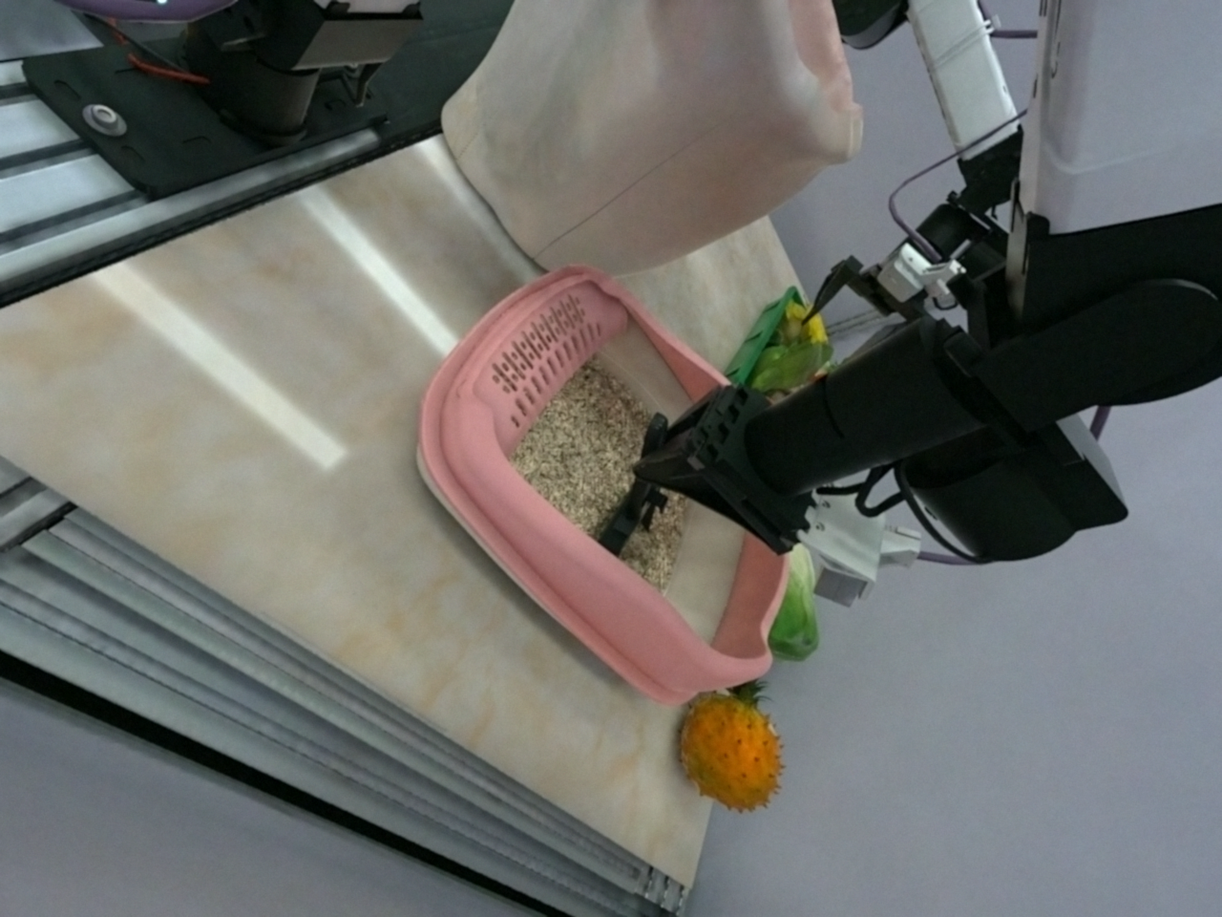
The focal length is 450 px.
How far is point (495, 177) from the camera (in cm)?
41.1
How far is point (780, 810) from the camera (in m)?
0.51
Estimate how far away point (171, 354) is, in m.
0.26
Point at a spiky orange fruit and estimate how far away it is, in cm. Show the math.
Position in the image: (717, 733)
Endpoints: (677, 760), (777, 740)
Apparent size = √((777 - 677)² + (760 - 740)²) = 102 px
True size ≈ 10.8 cm
Depth = focal length × true size / apparent size = 450 × 10.8 / 102 = 47.6 cm
